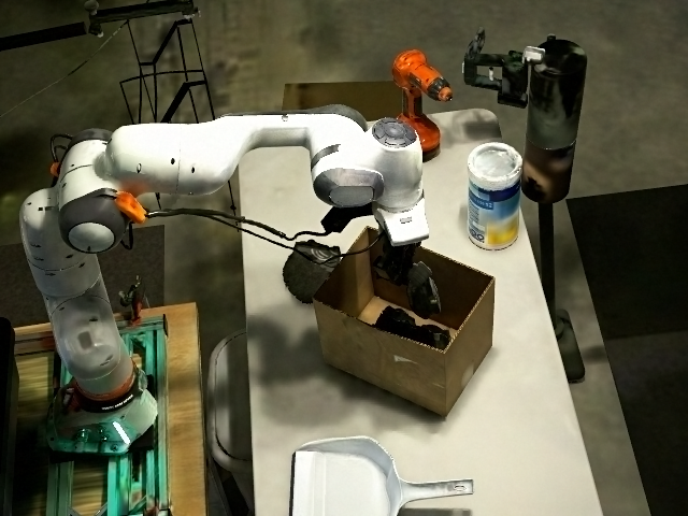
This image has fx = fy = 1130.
(1) Distance of the point at (221, 266) from the lens in m?
Solution: 3.54m
(2) What depth would a depth sensor at the camera report for the black glove at (415, 282) in m?
Solution: 2.00m
(3) Identify the one closer to the camera: the white dustpan at (318, 487) or the orange cordless drill at (405, 67).
Solution: the white dustpan
(4) how far away is the wipes canister at (497, 224) from the camera in this shot
In m, please.
Solution: 2.31m
